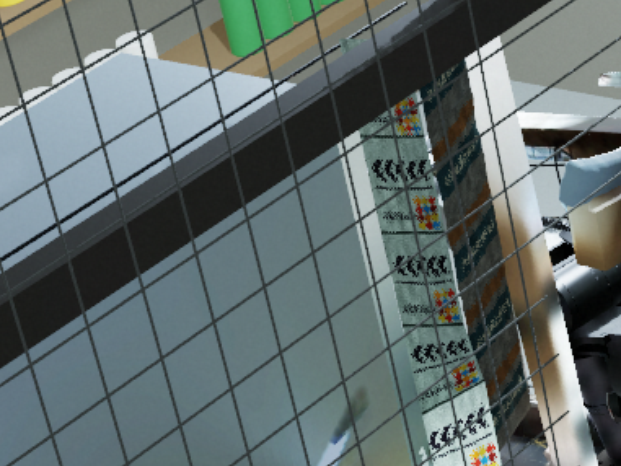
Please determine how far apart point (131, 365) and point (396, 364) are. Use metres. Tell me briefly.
Close to 0.28 m.
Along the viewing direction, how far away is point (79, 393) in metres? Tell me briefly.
The camera is 1.74 m from point (79, 393).
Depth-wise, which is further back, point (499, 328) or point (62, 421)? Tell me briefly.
That would be point (499, 328).
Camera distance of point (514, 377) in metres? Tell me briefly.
It's about 2.11 m away.
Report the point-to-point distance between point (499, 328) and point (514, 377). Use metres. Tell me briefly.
Looks like 0.05 m.
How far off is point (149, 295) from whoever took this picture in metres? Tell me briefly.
Maybe 1.78 m.
